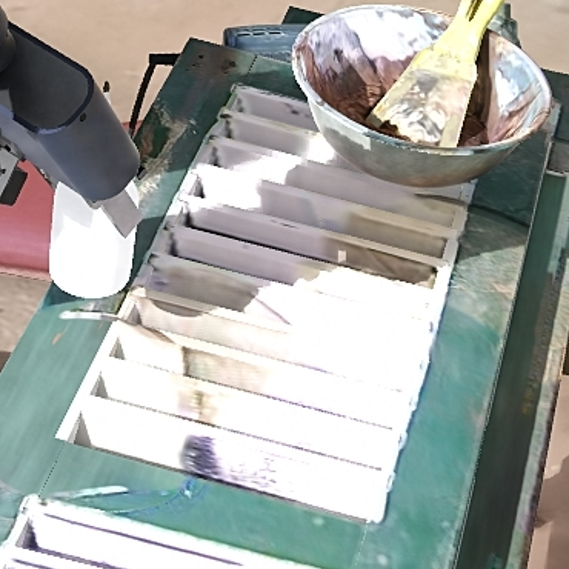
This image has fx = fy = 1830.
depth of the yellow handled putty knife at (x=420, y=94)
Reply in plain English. From the viewpoint of this photo, the yellow handled putty knife at (x=420, y=94) is 5.1 feet away.
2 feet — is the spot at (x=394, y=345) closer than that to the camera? No.
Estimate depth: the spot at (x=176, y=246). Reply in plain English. Measured from the camera, the spot at (x=176, y=246) is 4.6 feet away.
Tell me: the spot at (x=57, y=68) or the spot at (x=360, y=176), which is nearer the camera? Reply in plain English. Checking the spot at (x=57, y=68) against the spot at (x=360, y=176), the one with less depth is the spot at (x=57, y=68).
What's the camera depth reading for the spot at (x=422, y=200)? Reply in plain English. The z-distance from the camera to the spot at (x=422, y=200) is 4.9 feet.
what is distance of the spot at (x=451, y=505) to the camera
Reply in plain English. The distance between the lens and the spot at (x=451, y=505) is 4.0 feet.
